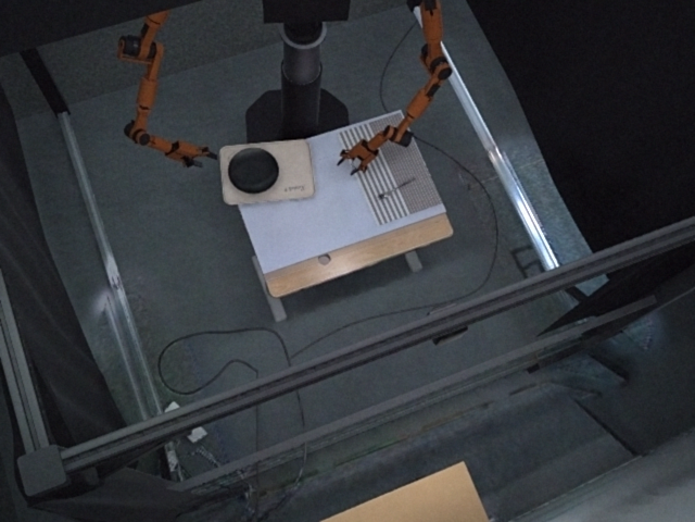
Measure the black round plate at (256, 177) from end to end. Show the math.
Actual size ≈ 20.7 cm
Edge pixels: (228, 170), (279, 170)
Apparent size = 279 − 228 = 51 px
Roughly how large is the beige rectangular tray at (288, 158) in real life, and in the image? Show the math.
Actual size ≈ 37.5 cm
Edge pixels: (221, 176), (312, 167)
Apparent size = √((312 − 221)² + (176 − 167)²) = 91 px
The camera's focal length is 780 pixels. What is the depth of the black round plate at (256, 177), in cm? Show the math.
Depth = focal length × actual size / apparent size = 780 × 20.7 / 51 = 316.6 cm
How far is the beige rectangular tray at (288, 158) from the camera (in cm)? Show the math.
Depth = focal length × actual size / apparent size = 780 × 37.5 / 91 = 321.4 cm
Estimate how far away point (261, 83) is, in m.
4.029
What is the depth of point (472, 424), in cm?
356.5
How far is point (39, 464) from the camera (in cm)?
139.3
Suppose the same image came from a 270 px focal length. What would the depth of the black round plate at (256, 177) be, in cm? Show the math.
Depth = focal length × actual size / apparent size = 270 × 20.7 / 51 = 109.6 cm
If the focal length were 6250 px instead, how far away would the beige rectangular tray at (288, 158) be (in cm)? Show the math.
Depth = focal length × actual size / apparent size = 6250 × 37.5 / 91 = 2575.5 cm
